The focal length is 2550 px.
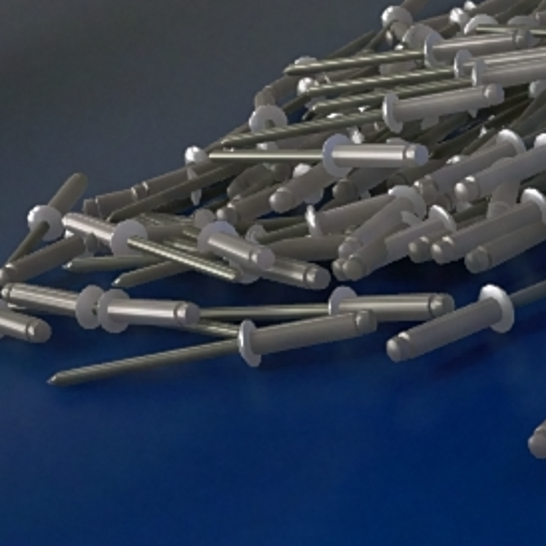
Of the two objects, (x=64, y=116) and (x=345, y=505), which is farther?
(x=64, y=116)

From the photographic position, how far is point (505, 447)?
0.29 m

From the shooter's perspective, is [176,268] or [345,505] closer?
[345,505]

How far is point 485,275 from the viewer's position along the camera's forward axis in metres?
0.34

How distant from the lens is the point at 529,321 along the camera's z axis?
32.3 centimetres

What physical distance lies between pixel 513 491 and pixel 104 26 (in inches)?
11.26

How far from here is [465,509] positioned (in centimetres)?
27.5

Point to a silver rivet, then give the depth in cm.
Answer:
[449,50], 40.0 cm

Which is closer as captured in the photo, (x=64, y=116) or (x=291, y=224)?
(x=291, y=224)

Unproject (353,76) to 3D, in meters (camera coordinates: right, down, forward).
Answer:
(0.014, -0.033, 0.430)

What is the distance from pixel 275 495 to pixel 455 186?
7.9 cm

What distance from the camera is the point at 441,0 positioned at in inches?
19.52

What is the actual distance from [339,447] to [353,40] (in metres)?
0.19

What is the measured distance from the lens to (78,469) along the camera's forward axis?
0.31 m

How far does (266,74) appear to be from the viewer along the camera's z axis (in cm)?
47.3

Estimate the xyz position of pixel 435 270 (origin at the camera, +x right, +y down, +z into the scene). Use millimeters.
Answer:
(22, 0, 349)

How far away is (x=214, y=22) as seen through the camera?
1.720 ft

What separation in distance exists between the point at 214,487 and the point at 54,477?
2.4 cm
